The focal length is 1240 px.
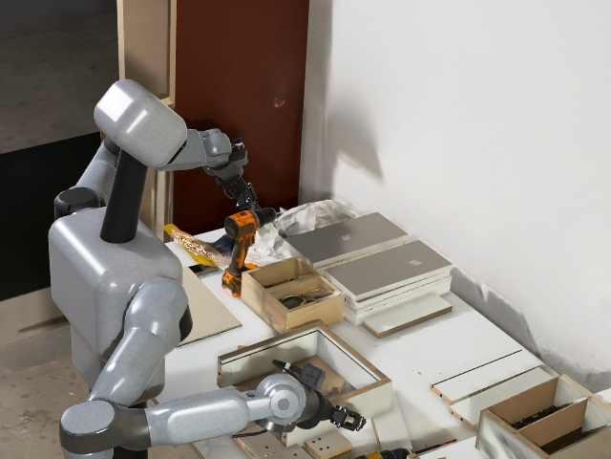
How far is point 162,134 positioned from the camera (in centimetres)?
242.1

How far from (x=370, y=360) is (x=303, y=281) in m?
0.288

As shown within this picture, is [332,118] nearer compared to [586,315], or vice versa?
[586,315]

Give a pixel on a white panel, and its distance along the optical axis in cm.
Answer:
(431, 305), 329.7 cm

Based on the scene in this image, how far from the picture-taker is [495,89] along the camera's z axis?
3.260 m

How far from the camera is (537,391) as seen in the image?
2.404 meters

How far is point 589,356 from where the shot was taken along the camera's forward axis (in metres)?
3.182

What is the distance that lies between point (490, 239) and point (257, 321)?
69.8 cm

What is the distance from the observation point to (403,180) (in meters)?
3.717

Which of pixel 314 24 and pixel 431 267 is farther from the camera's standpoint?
pixel 314 24

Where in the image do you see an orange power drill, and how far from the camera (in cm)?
[242,226], 322.2 cm

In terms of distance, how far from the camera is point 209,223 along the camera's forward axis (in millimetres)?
4164

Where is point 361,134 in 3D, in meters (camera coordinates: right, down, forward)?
(0.173, -0.294, 3.856)

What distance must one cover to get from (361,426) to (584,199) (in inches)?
37.20

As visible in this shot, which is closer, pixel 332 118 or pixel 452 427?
pixel 452 427

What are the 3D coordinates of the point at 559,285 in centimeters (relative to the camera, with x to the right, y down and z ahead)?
(65.8, 14.4, 321.8)

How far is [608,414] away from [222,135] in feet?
4.683

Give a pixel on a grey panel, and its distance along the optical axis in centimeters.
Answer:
(373, 269), 330.5 centimeters

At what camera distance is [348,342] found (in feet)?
10.367

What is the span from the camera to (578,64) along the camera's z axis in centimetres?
297.7
